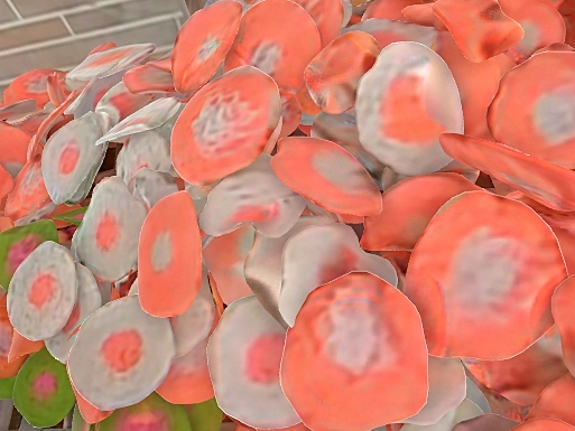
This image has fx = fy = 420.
Need depth of the surface at <47, 155> from the camera.
I'd say 361 millimetres.

For the surface at <454, 411> and the surface at <47, 254>, whose distance to the camera is larger?
The surface at <47, 254>, it's more distant.

distance the surface at <47, 254> and the surface at <524, 15>
~373 millimetres

what's the real distance the surface at <354, 160> to the surface at <539, 113>
Best guess: 104 millimetres.

Report the depth value at the surface at <182, 318>.
About 235 millimetres.

